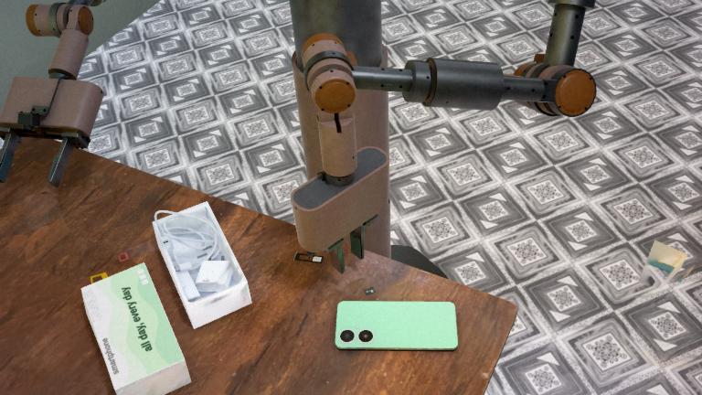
the mint green smartphone at (370, 336) real-world length - 0.168 meters
depth to the white charger plug at (220, 273) - 0.973 meters
the white charging cable at (165, 231) camera depth - 1.026 meters
